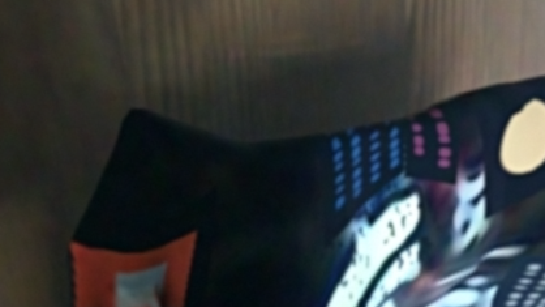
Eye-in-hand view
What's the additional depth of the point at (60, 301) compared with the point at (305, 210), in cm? 6.5 cm.
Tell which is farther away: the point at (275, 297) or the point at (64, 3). The point at (64, 3).
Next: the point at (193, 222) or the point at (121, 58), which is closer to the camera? The point at (193, 222).
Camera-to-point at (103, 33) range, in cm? 17.9 cm.
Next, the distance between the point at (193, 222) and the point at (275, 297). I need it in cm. 3.0 cm.
